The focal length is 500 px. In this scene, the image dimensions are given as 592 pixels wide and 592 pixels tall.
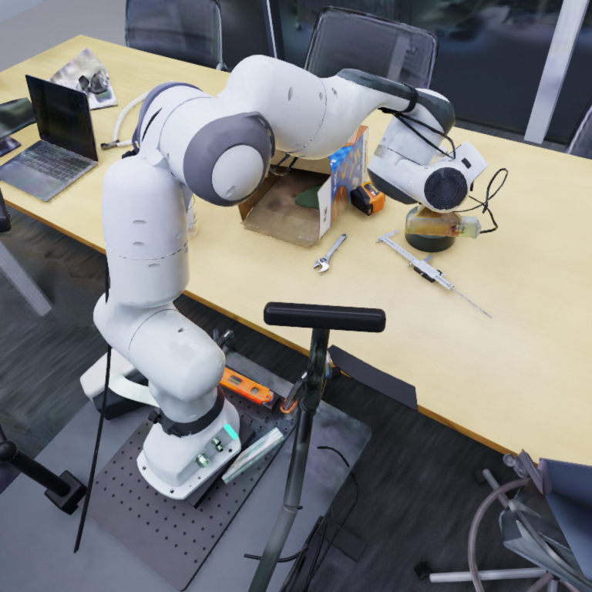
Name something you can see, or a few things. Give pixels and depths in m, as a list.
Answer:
- silver caliper (429, 274): 1.156 m
- laptop (40, 178): 1.576 m
- orange spirit level (260, 394): 1.108 m
- chair (551, 526): 1.063 m
- orange tape measure (371, 198): 1.294 m

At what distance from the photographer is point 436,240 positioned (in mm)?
1182

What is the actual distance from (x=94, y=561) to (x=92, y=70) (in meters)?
1.839

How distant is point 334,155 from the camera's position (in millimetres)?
1224

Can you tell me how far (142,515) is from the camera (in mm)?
1003

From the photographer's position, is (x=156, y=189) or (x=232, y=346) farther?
(x=232, y=346)

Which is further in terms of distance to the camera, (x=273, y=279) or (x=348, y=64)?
(x=348, y=64)

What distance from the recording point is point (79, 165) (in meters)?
1.599

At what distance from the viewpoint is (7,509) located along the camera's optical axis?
105.2cm

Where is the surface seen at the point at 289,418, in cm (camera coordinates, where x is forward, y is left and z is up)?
(109.9, 1.5, -27.2)

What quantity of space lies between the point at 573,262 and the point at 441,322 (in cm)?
35.9

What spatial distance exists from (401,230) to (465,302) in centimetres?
26.9

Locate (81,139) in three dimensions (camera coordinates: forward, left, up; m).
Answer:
(1.590, 0.688, 0.503)

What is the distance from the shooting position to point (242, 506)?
39.51 inches

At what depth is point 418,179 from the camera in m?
0.817

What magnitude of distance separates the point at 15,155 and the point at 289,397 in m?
1.326

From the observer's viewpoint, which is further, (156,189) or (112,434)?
(112,434)

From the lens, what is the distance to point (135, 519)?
0.999 metres
